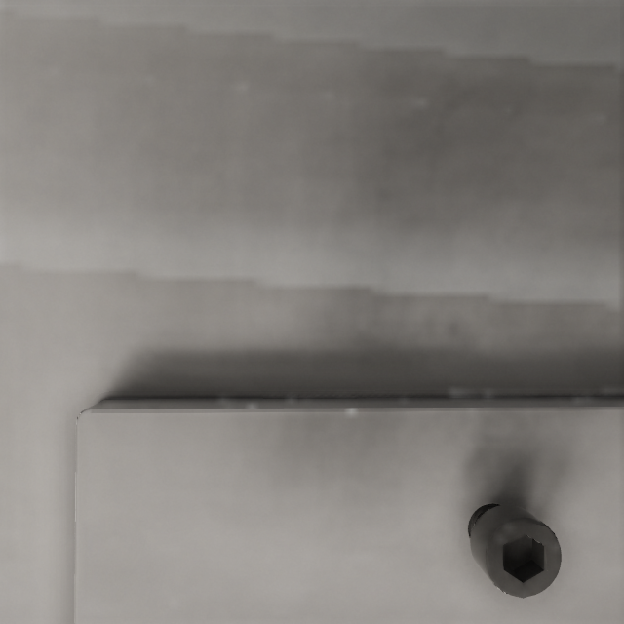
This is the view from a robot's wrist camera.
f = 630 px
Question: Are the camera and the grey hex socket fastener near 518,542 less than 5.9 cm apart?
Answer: no

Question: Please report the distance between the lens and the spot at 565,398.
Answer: approximately 13.0 cm

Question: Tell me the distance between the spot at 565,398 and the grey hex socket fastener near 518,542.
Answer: approximately 3.6 cm

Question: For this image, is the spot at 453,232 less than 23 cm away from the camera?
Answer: yes

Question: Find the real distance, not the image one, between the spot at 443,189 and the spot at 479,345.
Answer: approximately 3.3 cm

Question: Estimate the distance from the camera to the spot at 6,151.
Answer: approximately 12.5 cm

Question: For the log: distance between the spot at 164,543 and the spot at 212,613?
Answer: approximately 1.5 cm

